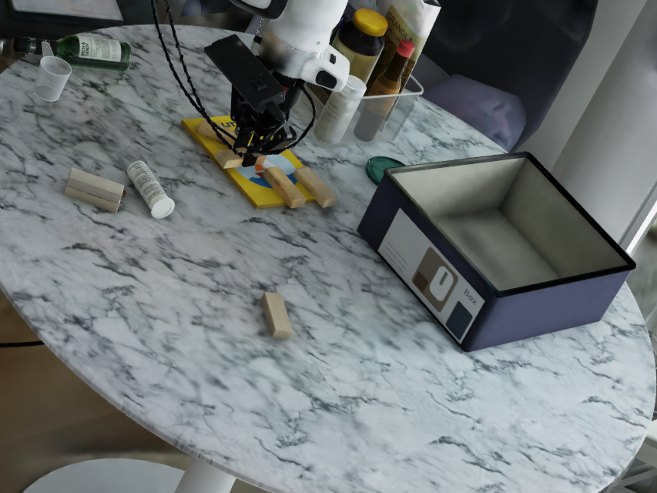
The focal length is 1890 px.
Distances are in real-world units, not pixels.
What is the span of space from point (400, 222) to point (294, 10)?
0.345 m

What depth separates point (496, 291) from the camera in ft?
8.405

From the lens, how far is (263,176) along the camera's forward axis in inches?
108.49

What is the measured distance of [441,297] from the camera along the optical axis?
2.640 meters

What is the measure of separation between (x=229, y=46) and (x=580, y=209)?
0.596 meters

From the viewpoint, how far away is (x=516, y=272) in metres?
2.829

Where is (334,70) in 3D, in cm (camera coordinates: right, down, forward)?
(0.9, -24.3, 261.8)

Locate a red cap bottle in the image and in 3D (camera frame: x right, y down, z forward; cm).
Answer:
[388,78], at (9.2, -25.5, 288.6)

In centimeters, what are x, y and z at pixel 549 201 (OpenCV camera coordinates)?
(33.5, -6.8, 286.6)

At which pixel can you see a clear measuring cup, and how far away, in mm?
(52, 68), 2722 mm

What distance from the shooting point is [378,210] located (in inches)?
106.83

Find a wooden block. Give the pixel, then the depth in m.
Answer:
[281, 179], 2.745 m

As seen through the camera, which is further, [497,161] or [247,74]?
[497,161]

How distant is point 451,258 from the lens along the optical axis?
2617 millimetres

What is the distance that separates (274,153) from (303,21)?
0.598ft

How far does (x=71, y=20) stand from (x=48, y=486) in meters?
0.866

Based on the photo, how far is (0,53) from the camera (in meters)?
3.384

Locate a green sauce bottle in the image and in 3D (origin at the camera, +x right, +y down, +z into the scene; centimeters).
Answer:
(98, 59), at (-33.9, -27.5, 279.1)

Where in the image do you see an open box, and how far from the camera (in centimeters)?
(485, 274), 279.3 centimeters

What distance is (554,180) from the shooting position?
2.854m

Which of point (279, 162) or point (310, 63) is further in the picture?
point (279, 162)

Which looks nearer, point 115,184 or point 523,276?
point 115,184
